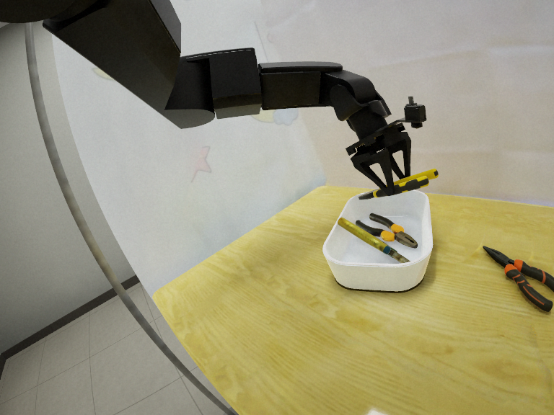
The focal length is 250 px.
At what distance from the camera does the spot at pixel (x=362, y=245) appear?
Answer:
17.3 inches
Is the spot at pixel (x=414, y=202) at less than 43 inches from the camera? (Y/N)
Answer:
Y
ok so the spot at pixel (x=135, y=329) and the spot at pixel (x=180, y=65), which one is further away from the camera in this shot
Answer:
The spot at pixel (x=135, y=329)
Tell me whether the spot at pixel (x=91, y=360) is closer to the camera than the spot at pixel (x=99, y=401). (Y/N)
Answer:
N
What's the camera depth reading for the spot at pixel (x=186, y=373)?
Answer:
23.3 inches
